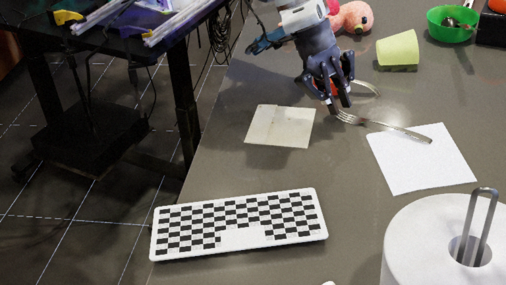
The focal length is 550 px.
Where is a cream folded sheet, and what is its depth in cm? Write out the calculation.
Pixel: (286, 128)
Opposite edges: (251, 123), (311, 128)
Size in pixels = sqrt((311 - 251)^2 + (128 - 123)^2) = 60 px
Physical size: about 12.3 cm
Distance = focal length * physical size / size in pixels = 550 * 12.3 / 60 = 112.8 cm
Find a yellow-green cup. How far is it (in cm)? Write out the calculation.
Pixel: (406, 55)
Opposite edges: (376, 48), (418, 46)
Size in pixels = sqrt((418 - 376)^2 + (48 - 46)^2) = 42 px
Physical size: about 8.9 cm
Distance = focal length * physical size / size in pixels = 550 * 8.9 / 42 = 116.5 cm
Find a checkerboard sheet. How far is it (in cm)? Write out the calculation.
Pixel: (228, 216)
Opposite edges: (151, 234), (322, 212)
Size in pixels = sqrt((322 - 151)^2 + (234 - 212)^2) = 172 px
Physical size: about 27.4 cm
Distance = focal length * physical size / size in pixels = 550 * 27.4 / 172 = 87.6 cm
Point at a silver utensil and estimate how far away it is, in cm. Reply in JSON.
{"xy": [424, 138], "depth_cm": 102.2}
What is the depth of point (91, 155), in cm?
222.0
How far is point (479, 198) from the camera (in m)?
0.61
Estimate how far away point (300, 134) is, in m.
1.07
